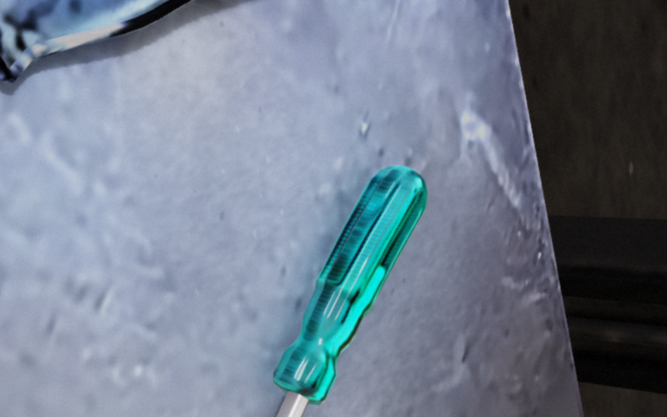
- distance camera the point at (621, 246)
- 857 mm
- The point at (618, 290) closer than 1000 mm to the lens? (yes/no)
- yes
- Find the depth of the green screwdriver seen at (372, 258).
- 401 mm
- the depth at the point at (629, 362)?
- 844 mm
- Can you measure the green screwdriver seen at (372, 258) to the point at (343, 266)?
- 11 mm
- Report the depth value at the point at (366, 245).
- 403 mm
